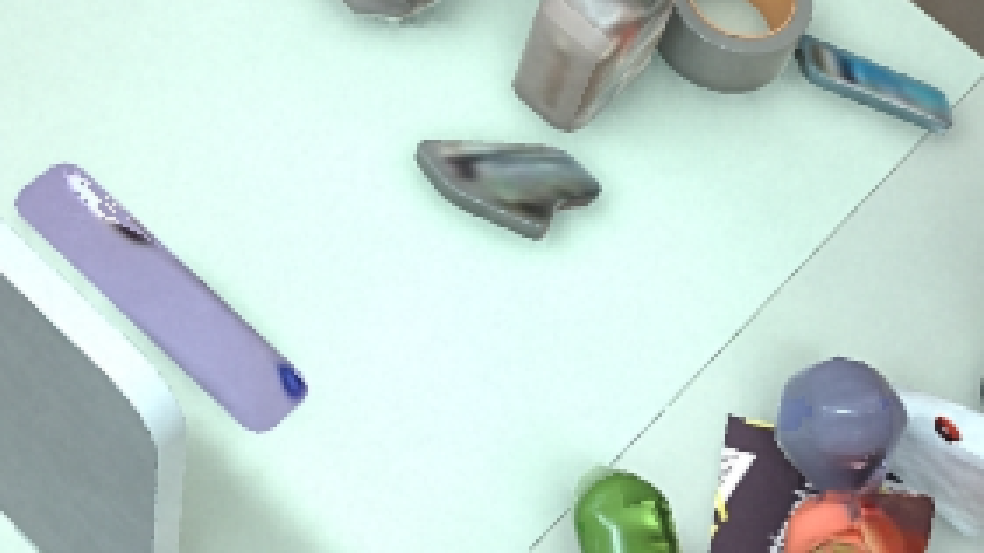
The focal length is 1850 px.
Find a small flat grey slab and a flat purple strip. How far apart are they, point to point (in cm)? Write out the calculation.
Small flat grey slab: at (558, 183), depth ≈ 118.7 cm
Flat purple strip: at (176, 313), depth ≈ 110.5 cm
Offset in the image plane ≈ 24.5 cm
Depth offset = 118.7 - 110.5 = 8.2 cm
Straight-line distance = √(offset in the image plane² + depth offset²) = √(24.5² + 8.2²) = 25.8 cm
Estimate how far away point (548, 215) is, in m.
1.174
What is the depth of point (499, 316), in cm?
115.4
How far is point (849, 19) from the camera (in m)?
1.319
